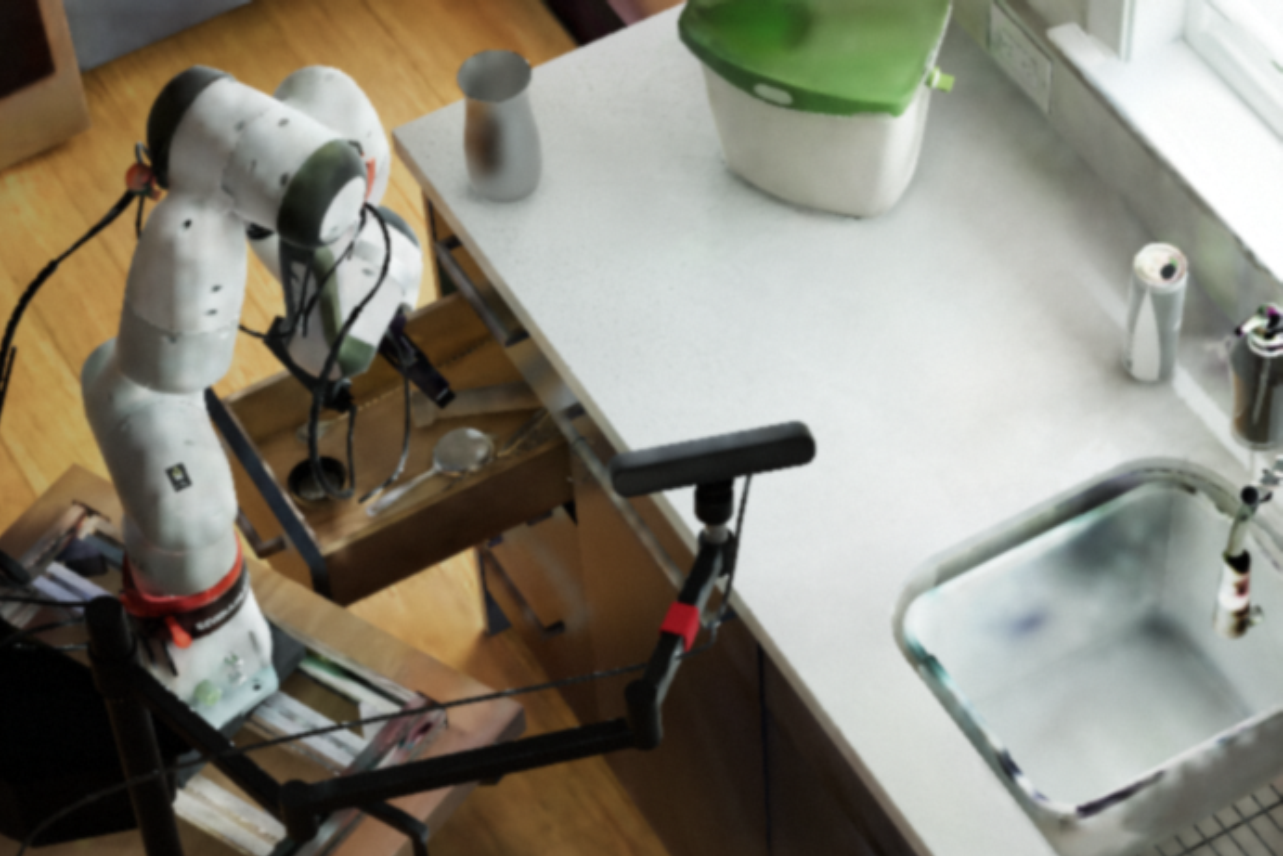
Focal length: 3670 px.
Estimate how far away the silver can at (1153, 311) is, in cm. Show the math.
True span ~ 5.6 cm
Edge pixels: (1127, 308), (1182, 315)
Apparent span = sqrt((1182 - 1127)**2 + (315 - 308)**2) = 55 px
Depth = focal length * true span / apparent span = 3670 * 5.6 / 55 = 373.7 cm
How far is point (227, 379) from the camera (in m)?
5.112
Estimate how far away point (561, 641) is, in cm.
448.2
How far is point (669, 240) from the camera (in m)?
3.977
